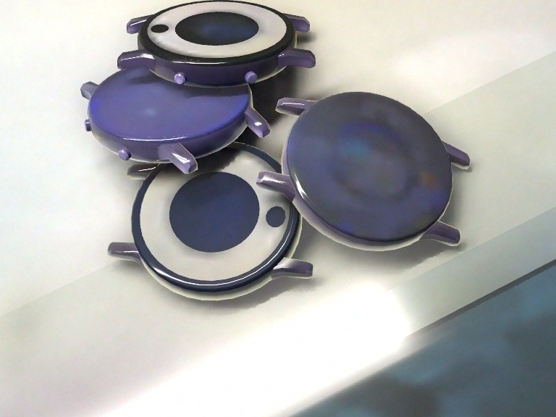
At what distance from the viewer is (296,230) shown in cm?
23.5

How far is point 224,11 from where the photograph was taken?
270 millimetres

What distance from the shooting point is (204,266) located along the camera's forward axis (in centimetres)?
23.1

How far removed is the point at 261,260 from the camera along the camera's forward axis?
231 mm

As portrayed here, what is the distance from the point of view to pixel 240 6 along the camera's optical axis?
0.899ft

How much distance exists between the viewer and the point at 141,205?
241 millimetres

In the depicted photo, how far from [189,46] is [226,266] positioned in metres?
0.066

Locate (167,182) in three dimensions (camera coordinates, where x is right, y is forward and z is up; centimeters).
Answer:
(-3.2, 24.4, 0.8)

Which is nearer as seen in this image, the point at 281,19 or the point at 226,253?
the point at 226,253

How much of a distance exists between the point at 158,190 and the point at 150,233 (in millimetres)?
14

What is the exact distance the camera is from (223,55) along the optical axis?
24.4 cm

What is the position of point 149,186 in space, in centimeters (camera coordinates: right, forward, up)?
(-3.7, 24.4, 0.6)

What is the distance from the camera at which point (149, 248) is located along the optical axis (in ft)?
0.770

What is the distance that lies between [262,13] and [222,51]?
3.0 centimetres

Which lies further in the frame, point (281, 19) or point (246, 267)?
point (281, 19)

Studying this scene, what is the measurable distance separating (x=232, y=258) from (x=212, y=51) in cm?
6.1

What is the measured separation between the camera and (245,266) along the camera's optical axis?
230mm

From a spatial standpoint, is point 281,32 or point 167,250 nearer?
point 167,250

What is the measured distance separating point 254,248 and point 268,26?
0.237 ft

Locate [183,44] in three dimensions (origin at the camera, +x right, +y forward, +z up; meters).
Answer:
(-0.028, 0.250, 0.048)
